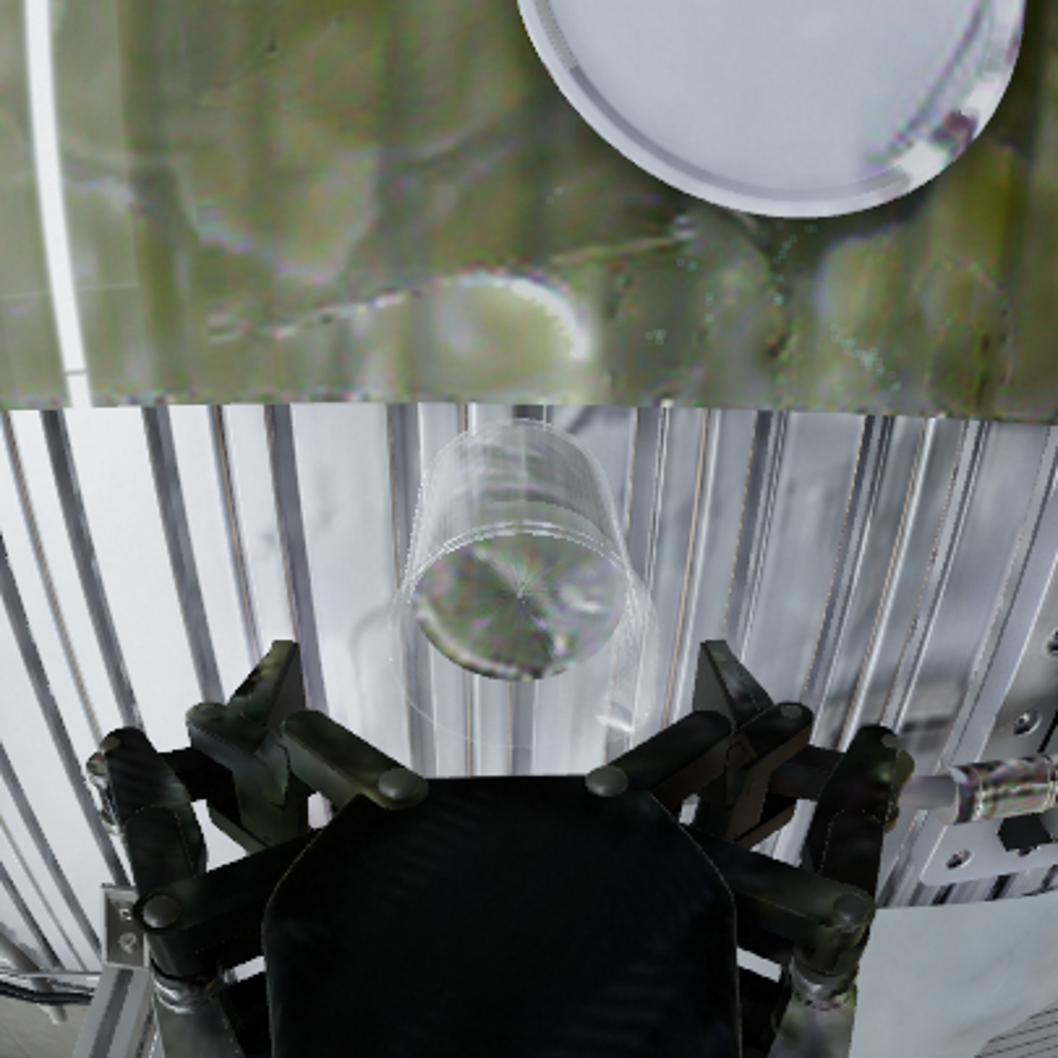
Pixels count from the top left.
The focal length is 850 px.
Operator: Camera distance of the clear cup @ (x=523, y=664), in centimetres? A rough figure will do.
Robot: It's 24 centimetres away.
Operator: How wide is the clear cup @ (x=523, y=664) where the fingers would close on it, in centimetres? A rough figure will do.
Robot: Around 6 centimetres across.
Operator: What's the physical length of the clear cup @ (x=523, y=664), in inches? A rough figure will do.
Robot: close to 4 inches
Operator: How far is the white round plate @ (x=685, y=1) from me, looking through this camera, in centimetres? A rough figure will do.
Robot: The camera is 19 centimetres from the white round plate @ (x=685, y=1).
